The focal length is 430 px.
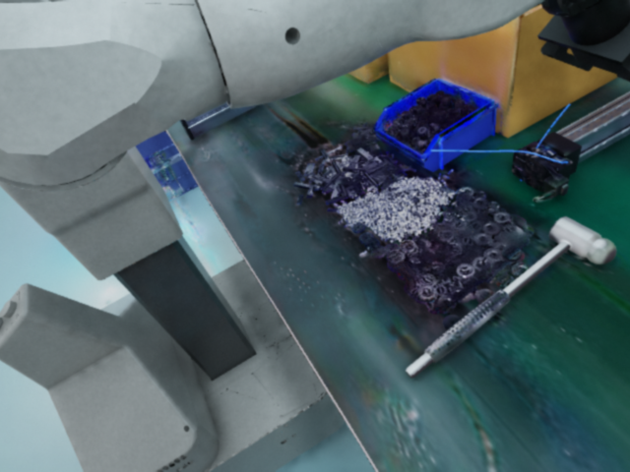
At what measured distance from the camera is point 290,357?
40.27 inches

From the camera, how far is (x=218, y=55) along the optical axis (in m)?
0.278

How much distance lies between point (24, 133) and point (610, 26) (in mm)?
504

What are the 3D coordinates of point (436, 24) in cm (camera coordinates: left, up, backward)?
(-9.1, 15.9, -32.6)

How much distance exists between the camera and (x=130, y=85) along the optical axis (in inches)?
10.12

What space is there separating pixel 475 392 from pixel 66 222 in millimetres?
571

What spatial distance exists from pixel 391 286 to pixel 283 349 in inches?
23.09

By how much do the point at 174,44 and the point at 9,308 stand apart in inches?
27.17

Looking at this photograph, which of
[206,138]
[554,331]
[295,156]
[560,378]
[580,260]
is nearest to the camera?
[560,378]

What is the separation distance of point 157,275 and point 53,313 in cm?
19.5

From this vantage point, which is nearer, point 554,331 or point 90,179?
point 90,179

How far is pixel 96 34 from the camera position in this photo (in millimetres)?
246

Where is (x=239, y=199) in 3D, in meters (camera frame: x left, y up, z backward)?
(0.122, 0.060, -0.706)

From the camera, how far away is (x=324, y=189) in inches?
26.10

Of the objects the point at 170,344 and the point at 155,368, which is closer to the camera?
the point at 155,368

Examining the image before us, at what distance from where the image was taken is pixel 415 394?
1.403 feet

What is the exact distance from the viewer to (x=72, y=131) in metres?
0.257

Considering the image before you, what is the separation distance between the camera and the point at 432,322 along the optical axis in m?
0.476

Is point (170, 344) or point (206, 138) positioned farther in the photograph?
point (170, 344)

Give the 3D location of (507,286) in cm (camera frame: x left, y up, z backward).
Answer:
(-20.6, -5.4, -46.6)

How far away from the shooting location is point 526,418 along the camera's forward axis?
15.37 inches

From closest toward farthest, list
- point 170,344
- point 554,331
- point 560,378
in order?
point 560,378 → point 554,331 → point 170,344

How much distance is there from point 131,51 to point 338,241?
38.4 centimetres
